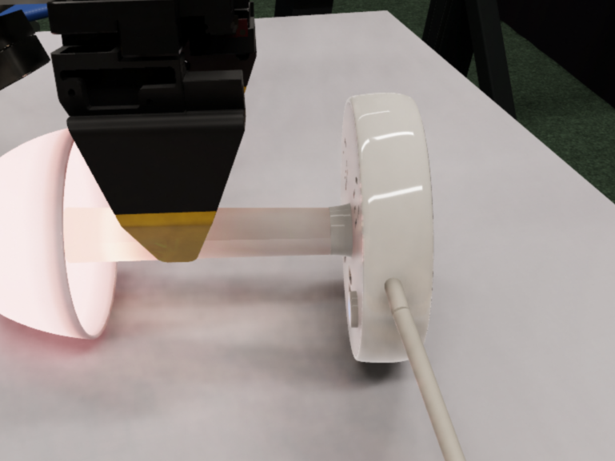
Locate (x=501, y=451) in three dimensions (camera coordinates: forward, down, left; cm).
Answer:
(33.8, 9.3, -8.1)

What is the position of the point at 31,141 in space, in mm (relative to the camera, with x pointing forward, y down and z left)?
(332, -37, 114)

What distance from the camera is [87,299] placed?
37.9 centimetres

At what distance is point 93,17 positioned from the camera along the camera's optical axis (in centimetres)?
26.2

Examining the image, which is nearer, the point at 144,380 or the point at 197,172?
the point at 197,172

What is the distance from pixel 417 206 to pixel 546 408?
127 mm

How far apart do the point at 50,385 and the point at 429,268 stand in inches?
6.55

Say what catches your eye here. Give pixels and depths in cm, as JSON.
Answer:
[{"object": "table lamp", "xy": [393, 143], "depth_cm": 30.8}]

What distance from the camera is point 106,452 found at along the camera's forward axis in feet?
1.021

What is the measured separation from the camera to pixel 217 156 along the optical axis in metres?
0.277

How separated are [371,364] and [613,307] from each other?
5.63 inches

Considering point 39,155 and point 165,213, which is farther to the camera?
point 39,155

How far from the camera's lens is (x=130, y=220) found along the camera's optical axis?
0.931 feet

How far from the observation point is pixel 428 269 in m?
0.302

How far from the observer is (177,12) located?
0.265m

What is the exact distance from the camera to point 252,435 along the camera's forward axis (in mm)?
328

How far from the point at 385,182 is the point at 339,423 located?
0.108m

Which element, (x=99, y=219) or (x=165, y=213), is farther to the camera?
(x=99, y=219)
